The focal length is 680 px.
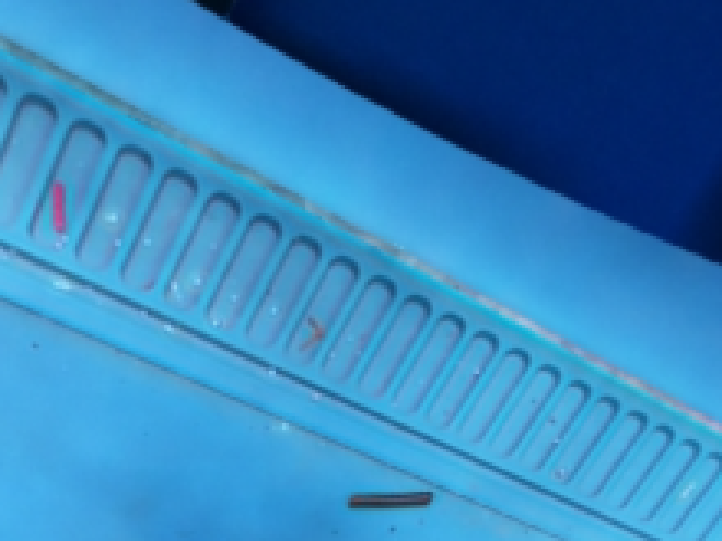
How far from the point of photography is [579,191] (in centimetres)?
11.3

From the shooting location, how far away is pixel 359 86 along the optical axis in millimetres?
99

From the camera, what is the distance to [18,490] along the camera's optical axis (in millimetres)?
91

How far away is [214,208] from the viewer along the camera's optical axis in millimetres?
93

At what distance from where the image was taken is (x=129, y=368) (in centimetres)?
9.4

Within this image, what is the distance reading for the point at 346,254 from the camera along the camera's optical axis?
10.0cm

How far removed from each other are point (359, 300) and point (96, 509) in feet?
0.170

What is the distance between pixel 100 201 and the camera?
0.288 feet

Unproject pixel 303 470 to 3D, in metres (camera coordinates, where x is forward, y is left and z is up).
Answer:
(0.106, 0.011, -0.033)

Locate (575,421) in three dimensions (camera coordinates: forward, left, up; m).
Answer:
(0.118, -0.033, -0.026)

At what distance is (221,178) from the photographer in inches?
3.64

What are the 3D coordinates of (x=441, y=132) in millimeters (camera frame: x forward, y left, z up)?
(104, -9, 18)

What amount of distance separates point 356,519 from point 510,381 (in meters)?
0.034

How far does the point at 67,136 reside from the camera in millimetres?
85
